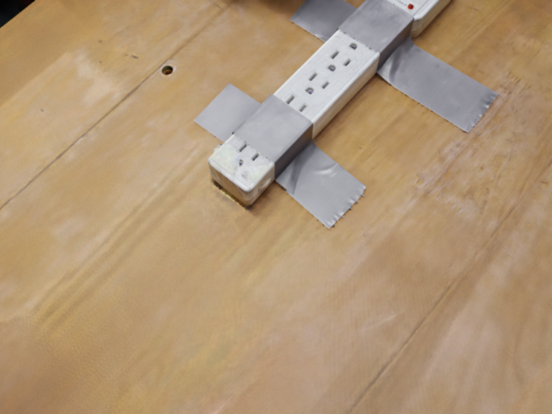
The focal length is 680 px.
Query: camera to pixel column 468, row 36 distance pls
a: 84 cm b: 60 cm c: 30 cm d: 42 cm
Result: b
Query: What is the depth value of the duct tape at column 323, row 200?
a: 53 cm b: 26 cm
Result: a
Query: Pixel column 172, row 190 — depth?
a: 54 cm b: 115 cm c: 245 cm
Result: a
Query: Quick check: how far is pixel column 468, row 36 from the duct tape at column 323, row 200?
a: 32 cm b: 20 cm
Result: b
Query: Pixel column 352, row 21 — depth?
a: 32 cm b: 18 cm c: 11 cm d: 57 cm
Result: d
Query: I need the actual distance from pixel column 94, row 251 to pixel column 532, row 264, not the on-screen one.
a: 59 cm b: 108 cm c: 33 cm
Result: c
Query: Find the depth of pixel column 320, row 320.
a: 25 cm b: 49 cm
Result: b
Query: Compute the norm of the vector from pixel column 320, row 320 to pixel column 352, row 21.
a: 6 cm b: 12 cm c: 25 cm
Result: c
